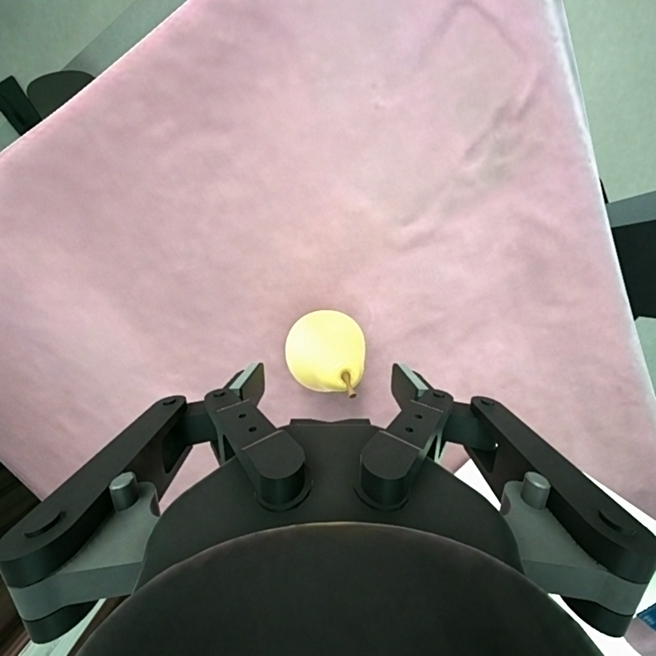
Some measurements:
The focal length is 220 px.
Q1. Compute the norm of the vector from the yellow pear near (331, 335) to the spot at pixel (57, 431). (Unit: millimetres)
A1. 357 millimetres

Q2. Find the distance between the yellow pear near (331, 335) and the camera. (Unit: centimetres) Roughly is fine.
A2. 16 centimetres

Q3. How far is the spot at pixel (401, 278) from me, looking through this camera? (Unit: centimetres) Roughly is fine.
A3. 22 centimetres

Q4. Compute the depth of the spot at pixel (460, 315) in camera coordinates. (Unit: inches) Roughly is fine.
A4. 9 inches

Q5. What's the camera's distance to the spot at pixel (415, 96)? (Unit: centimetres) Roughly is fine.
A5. 19 centimetres

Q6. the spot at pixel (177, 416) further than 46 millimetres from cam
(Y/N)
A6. Y

